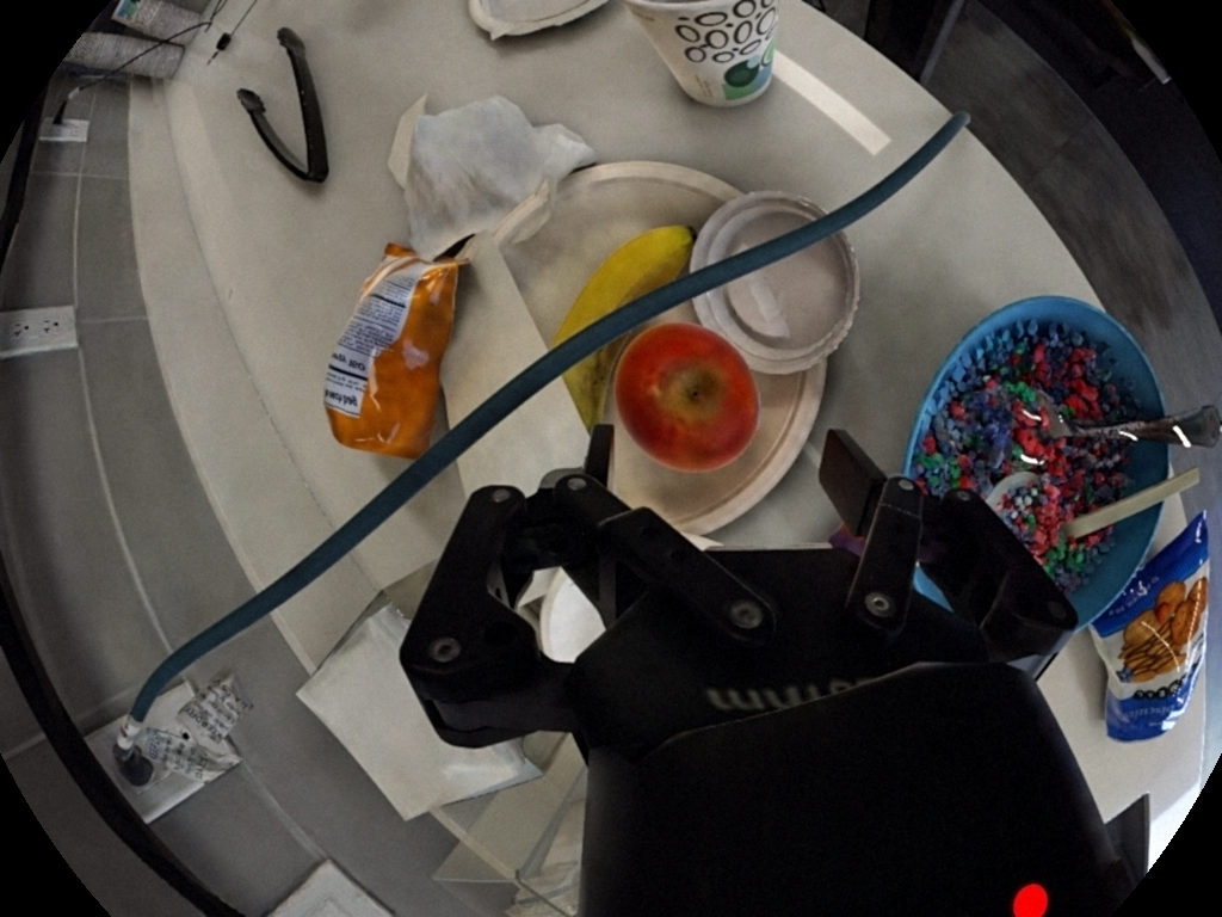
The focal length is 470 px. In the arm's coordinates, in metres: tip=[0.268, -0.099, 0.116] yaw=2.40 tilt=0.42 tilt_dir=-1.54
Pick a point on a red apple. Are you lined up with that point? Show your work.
Red apple: pixel (666, 381)
Spot straight below the gripper: (725, 428)
Error right in the image ≈ -0.026 m
Error up in the image ≈ 0.020 m
Image right, in the arm's axes = (cos(yaw), sin(yaw)) = (cos(2.40), sin(2.40)) = (-0.737, 0.675)
Image up, in the arm's axes = (-sin(yaw), cos(yaw)) = (-0.675, -0.737)
Move = error right * image right + error up * image up = -0.026 * (-0.737, 0.675) + 0.020 * (-0.675, -0.737) = (0.006, -0.032) m
Target = tip + move = (0.268, -0.099) + (0.006, -0.032) = (0.274, -0.131) m
Distance to move = sqrt(0.006^2 + (-0.032)^2) = 0.033 m
Lined up (within 0.02 m)? 0.033 >= 0.02, so no
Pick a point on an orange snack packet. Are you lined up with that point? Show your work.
Orange snack packet: pixel (392, 336)
Spot straight below the gripper: (725, 428)
Error right in the image ≈ -0.193 m
Error up in the image ≈ 0.047 m
Image right, in the arm's axes = (cos(yaw), sin(yaw)) = (cos(2.40), sin(2.40)) = (-0.737, 0.675)
Image up, in the arm's axes = (-sin(yaw), cos(yaw)) = (-0.675, -0.737)
Move = error right * image right + error up * image up = -0.193 * (-0.737, 0.675) + 0.047 * (-0.675, -0.737) = (0.111, -0.165) m
Target = tip + move = (0.268, -0.099) + (0.111, -0.165) = (0.379, -0.264) m
Distance to move = sqrt(0.111^2 + (-0.165)^2) = 0.199 m
Lined up (within 0.02 m)? 0.199 >= 0.02, so no
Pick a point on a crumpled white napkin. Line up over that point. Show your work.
Crumpled white napkin: pixel (488, 147)
Spot straight below the gripper: (725, 428)
Error right in the image ≈ -0.149 m
Error up in the image ≈ 0.171 m
Image right, in the arm's axes = (cos(yaw), sin(yaw)) = (cos(2.40), sin(2.40)) = (-0.737, 0.675)
Image up, in the arm's axes = (-sin(yaw), cos(yaw)) = (-0.675, -0.737)
Move = error right * image right + error up * image up = -0.149 * (-0.737, 0.675) + 0.171 * (-0.675, -0.737) = (-0.006, -0.227) m
Target = tip + move = (0.268, -0.099) + (-0.006, -0.227) = (0.262, -0.326) m
Distance to move = sqrt((-0.006)^2 + (-0.227)^2) = 0.227 m
Already lined up (within 0.02 m)? 0.227 >= 0.02, so no
